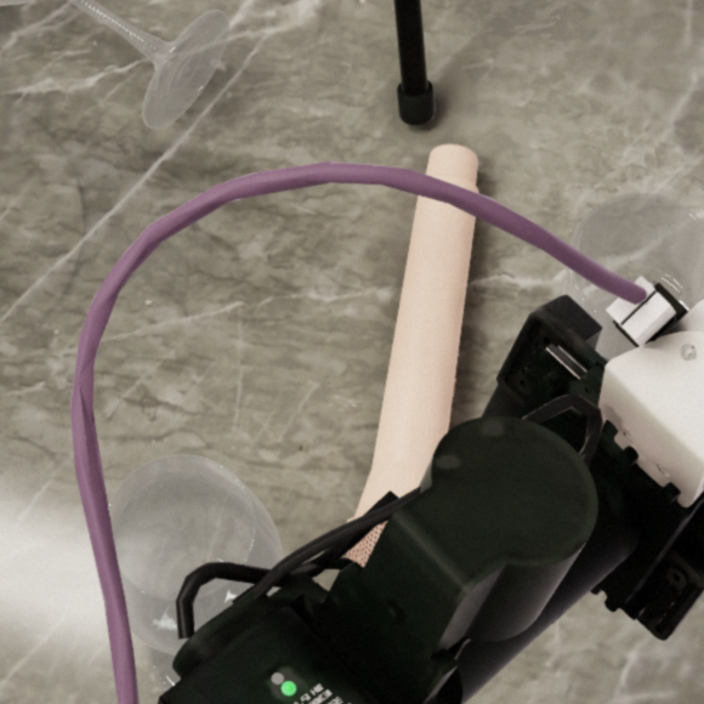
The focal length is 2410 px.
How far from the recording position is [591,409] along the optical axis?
2.825 feet

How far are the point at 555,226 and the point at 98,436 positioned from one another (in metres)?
0.25

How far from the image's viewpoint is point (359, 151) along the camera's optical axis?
4.076ft

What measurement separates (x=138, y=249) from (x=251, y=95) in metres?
0.49

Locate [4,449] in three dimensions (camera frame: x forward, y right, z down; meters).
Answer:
(1.192, -0.172, 0.048)

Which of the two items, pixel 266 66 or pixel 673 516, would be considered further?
pixel 266 66

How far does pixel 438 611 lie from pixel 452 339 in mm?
399

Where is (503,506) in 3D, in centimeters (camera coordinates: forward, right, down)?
(79.1, 5.0, 5.1)

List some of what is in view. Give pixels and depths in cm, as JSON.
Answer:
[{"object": "black music stand", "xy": [410, 112], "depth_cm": 123.2}]

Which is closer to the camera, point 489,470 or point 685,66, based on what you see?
point 489,470

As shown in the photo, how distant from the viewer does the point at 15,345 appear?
3.972ft

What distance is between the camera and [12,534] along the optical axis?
1176 mm

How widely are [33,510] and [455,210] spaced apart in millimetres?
255

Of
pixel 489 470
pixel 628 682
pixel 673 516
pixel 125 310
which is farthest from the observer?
pixel 125 310

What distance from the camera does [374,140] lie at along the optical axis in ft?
4.08

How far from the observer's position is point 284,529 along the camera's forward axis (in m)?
1.17

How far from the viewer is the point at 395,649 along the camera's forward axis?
2.680 feet

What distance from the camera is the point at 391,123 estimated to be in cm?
124.7
